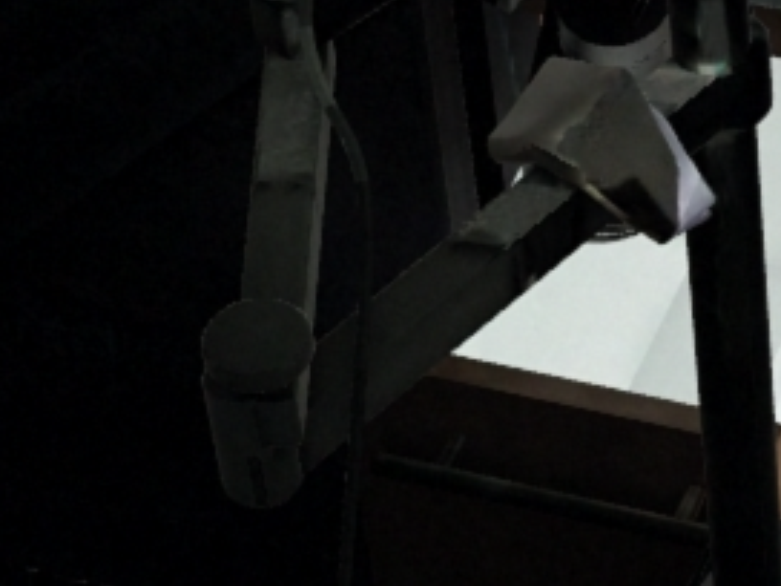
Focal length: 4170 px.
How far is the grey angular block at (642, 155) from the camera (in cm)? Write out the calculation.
Real size ≈ 8.5 cm
Edge pixels: (519, 94), (711, 190)
Apparent size = √((711 - 519)² + (190 - 94)²) = 215 px
Distance from the camera = focal length × real size / apparent size = 4170 × 8.5 / 215 = 164.9 cm
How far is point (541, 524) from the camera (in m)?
2.149
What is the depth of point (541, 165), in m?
1.597
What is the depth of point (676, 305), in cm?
250.3
